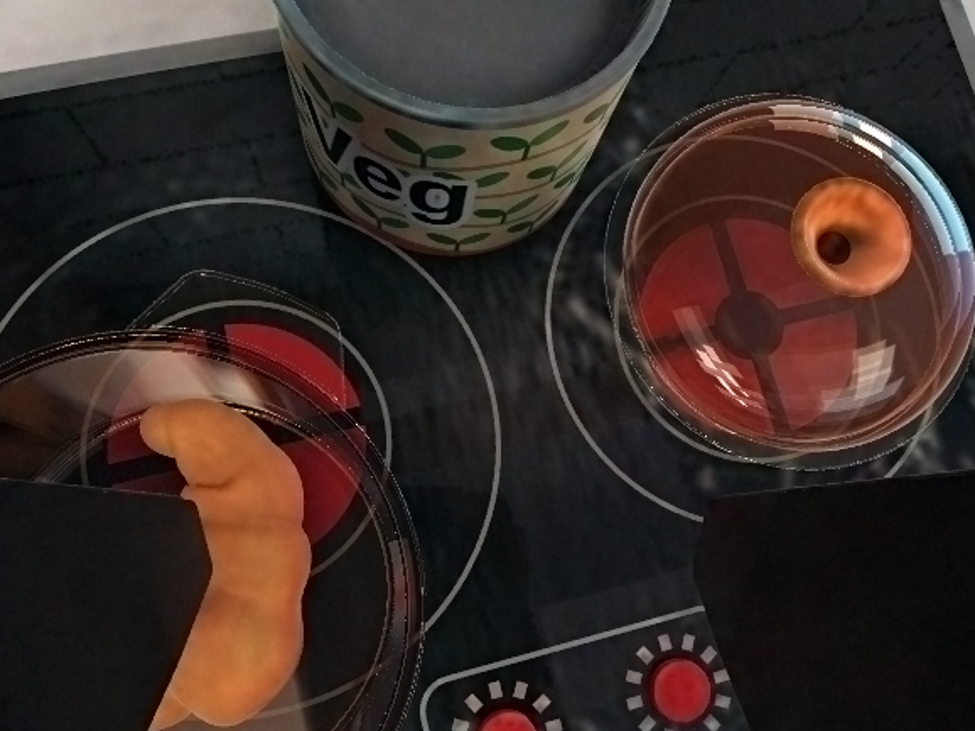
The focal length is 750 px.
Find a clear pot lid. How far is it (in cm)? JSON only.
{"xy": [825, 311], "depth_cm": 15.2}
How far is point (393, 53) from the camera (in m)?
0.120
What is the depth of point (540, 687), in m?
0.151
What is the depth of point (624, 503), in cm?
15.9
